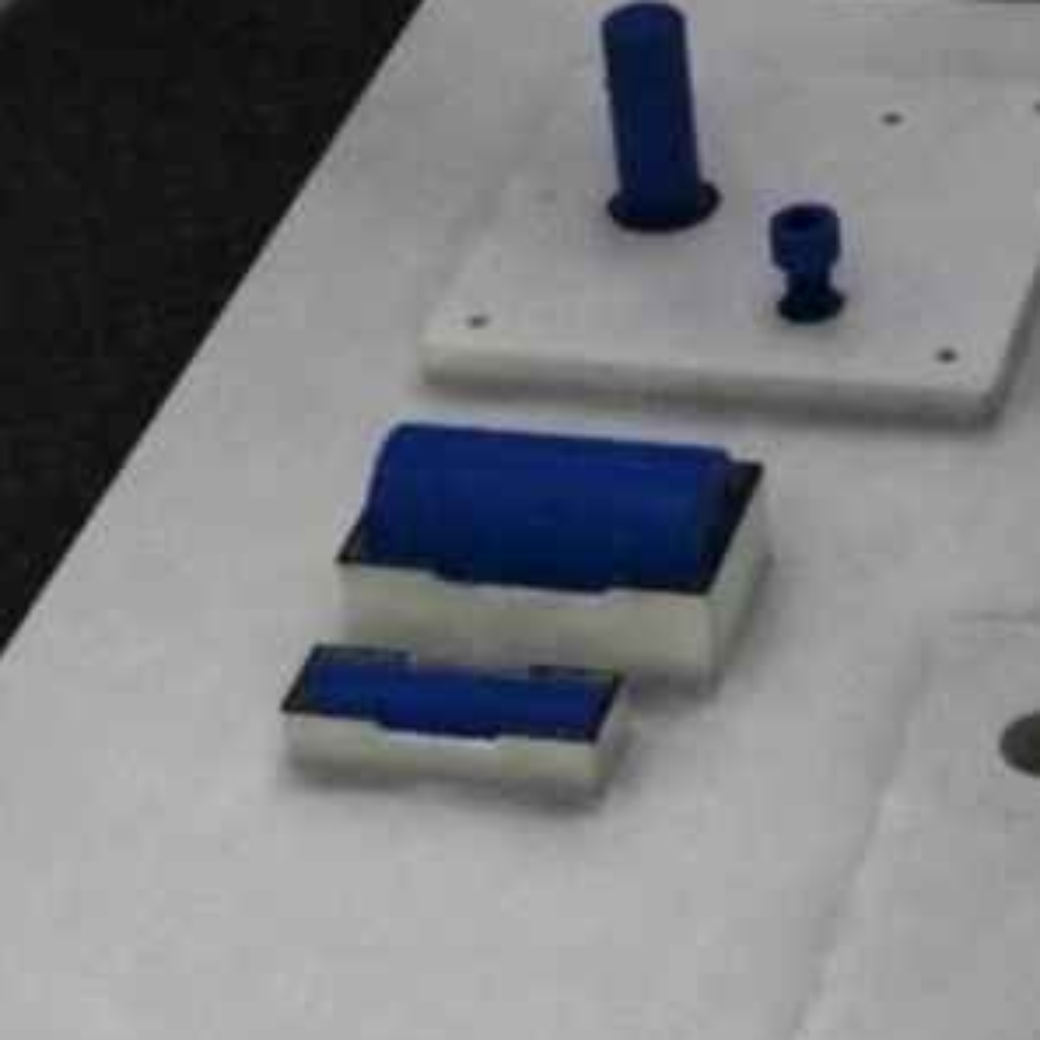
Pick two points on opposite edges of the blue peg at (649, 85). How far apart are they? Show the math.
Real span ~ 4.4 cm
Edges: (641, 4), (663, 227)
Apparent span = sqrt((663 - 641)**2 + (227 - 4)**2) = 224 px
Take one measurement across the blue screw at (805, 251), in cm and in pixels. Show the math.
Real span ~ 2.1 cm
Edges: (805, 203), (805, 318)
Apparent span = 318 - 203 = 115 px
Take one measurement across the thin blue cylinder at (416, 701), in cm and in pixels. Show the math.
Real span ~ 4.9 cm
Edges: (308, 690), (594, 719)
Apparent span = sqrt((594 - 308)**2 + (719 - 690)**2) = 287 px
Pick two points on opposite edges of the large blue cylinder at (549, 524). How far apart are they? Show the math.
Real span ~ 2.7 cm
Edges: (544, 588), (557, 434)
Apparent span = sqrt((557 - 544)**2 + (588 - 434)**2) = 155 px
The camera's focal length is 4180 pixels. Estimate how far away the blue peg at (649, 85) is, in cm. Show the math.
Distance = focal length * real span / apparent span = 4180 * 4.4 / 224 = 82.1 cm
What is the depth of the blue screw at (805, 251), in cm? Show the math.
Distance = focal length * real span / apparent span = 4180 * 2.1 / 115 = 76.3 cm
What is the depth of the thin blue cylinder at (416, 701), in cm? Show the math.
Distance = focal length * real span / apparent span = 4180 * 4.9 / 287 = 71.4 cm
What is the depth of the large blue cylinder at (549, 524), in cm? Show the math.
Distance = focal length * real span / apparent span = 4180 * 2.7 / 155 = 72.8 cm
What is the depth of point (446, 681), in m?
0.69
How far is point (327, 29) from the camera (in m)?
0.92
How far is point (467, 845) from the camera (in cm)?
67.6
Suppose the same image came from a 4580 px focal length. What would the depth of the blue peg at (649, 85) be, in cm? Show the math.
Distance = focal length * real span / apparent span = 4580 * 4.4 / 224 = 90.0 cm
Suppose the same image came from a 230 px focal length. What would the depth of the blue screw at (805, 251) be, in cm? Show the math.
Distance = focal length * real span / apparent span = 230 * 2.1 / 115 = 4.2 cm
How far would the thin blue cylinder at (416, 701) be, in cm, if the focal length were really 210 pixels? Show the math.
Distance = focal length * real span / apparent span = 210 * 4.9 / 287 = 3.6 cm
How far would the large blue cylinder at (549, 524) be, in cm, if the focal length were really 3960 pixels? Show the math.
Distance = focal length * real span / apparent span = 3960 * 2.7 / 155 = 69.0 cm
